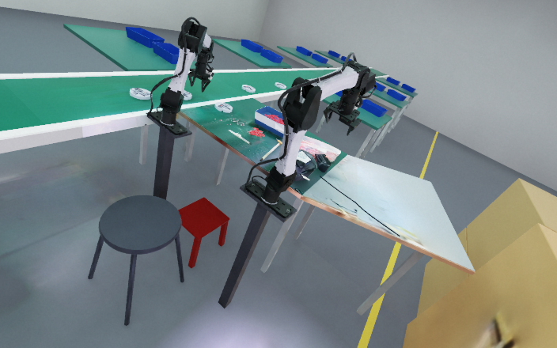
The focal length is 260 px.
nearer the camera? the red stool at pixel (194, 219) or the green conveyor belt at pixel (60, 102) the green conveyor belt
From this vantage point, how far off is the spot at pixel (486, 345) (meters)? 1.03 metres
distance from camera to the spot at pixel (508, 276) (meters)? 1.17 metres
